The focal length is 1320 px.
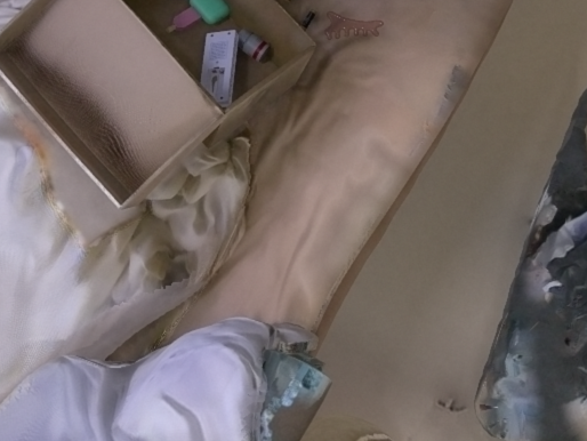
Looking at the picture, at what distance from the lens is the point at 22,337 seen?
5.645 feet

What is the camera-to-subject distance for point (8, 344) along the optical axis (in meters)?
1.72

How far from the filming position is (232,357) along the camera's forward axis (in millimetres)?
1636

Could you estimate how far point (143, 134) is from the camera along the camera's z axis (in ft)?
5.79

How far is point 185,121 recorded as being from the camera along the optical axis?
1.76 meters

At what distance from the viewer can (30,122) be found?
1759mm

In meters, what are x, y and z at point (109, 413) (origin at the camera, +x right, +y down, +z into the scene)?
(-0.238, 0.249, 1.695)

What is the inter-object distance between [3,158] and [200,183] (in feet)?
0.90

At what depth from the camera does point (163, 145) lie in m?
1.76

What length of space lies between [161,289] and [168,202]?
12.2 cm

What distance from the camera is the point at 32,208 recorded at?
174.1 cm

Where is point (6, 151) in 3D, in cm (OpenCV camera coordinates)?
(-38.1, -9.2, 172.7)
